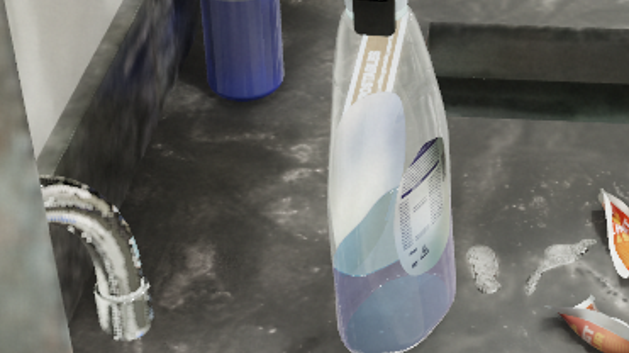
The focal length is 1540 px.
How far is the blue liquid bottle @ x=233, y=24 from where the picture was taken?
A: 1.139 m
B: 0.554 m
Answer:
A: 1.139 m
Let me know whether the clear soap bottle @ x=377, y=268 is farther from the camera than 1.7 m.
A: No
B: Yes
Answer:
A: No
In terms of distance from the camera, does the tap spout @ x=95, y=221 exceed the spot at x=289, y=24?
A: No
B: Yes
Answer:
A: No
